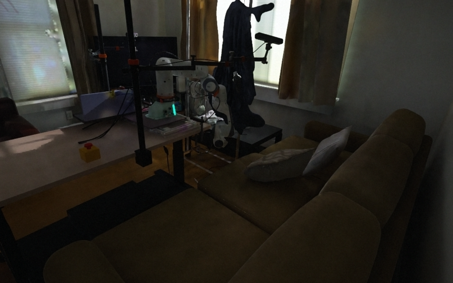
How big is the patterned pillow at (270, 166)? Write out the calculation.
True span ≈ 43.5 cm
Endpoints: (241, 173), (311, 158)
Apparent span = sqrt((311 - 241)^2 + (173 - 158)^2) = 72 px
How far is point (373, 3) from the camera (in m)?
1.98
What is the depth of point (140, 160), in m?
1.27
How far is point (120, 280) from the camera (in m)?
0.80
